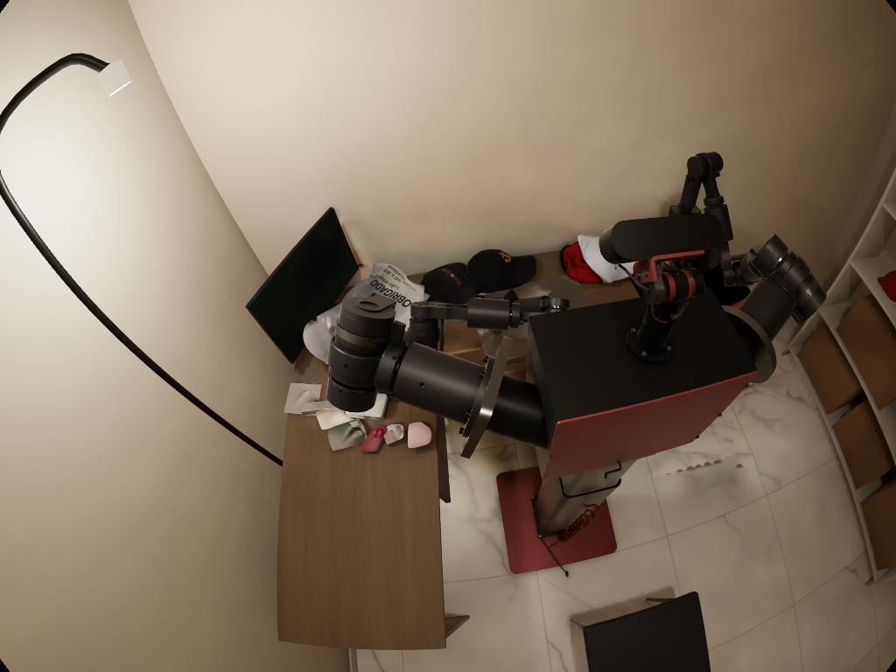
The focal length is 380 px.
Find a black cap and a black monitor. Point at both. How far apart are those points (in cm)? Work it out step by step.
Black cap: at (487, 266), depth ~ 123.6 cm
Black monitor: at (325, 268), depth ~ 115.8 cm
Offset in the image plane ~ 52.3 cm
Depth offset = 123.6 - 115.8 = 7.8 cm
Total distance = sqrt(offset in the image plane**2 + depth offset**2) = sqrt(52.3**2 + 7.8**2) = 52.9 cm
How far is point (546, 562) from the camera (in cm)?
135.8
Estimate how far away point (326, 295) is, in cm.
119.9
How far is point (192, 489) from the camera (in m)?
0.714
